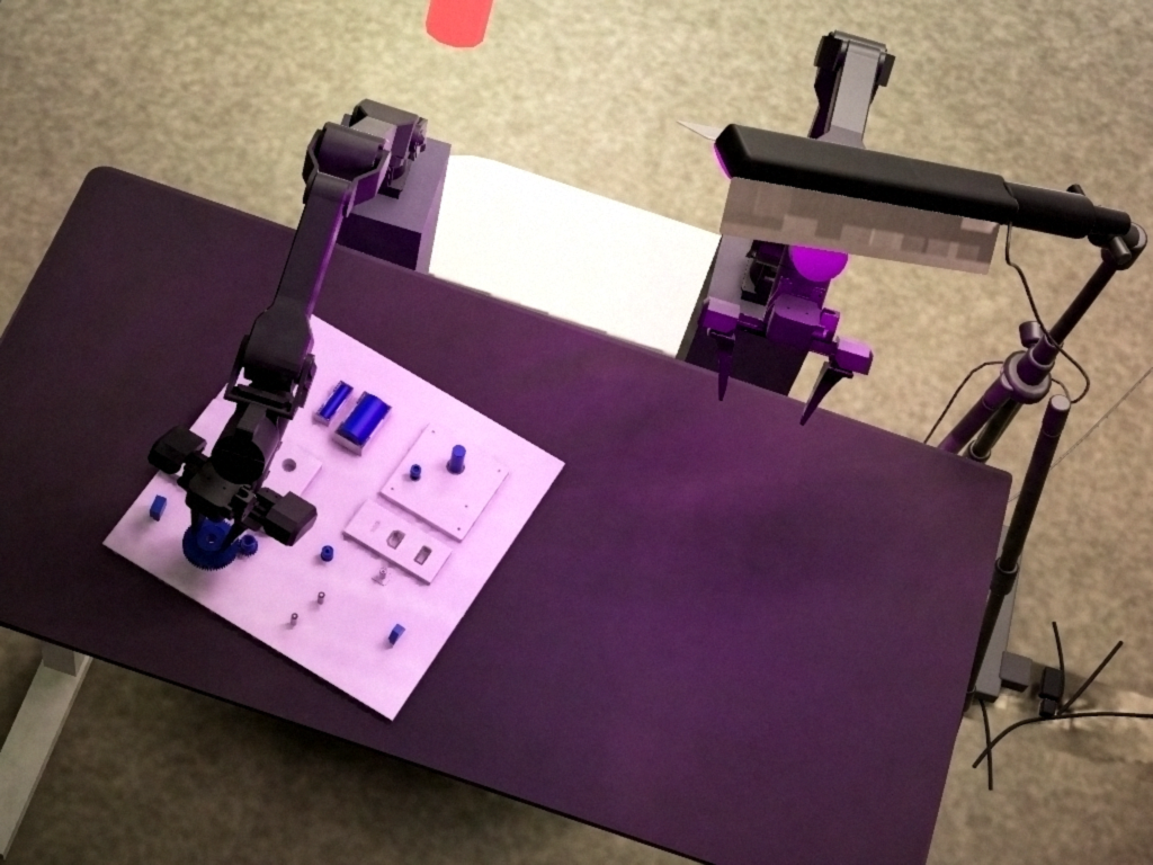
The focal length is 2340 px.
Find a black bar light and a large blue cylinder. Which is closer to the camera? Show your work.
Black bar light: pixel (928, 199), depth ~ 226.0 cm
Large blue cylinder: pixel (366, 426), depth ~ 270.8 cm
Depths: 226.0 < 270.8
Closer to the camera: black bar light
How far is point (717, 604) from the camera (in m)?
2.710
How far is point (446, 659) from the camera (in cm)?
262.8
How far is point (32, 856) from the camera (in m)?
3.314
